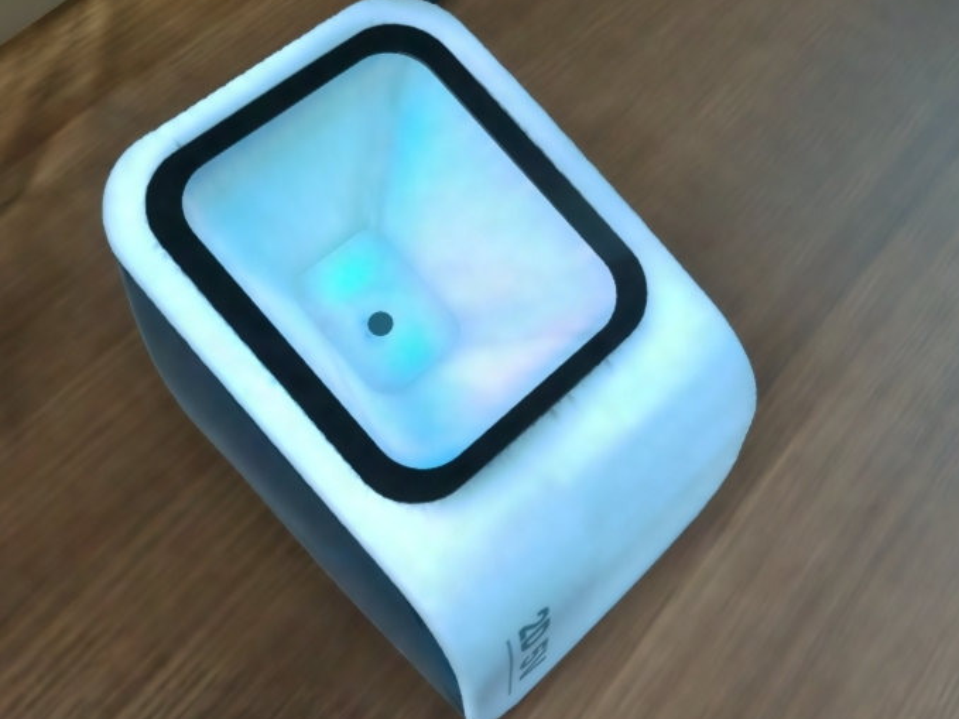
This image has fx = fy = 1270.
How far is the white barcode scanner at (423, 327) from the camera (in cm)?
25.8
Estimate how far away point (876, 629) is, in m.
0.289
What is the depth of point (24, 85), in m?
0.363
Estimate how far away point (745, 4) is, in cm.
40.0
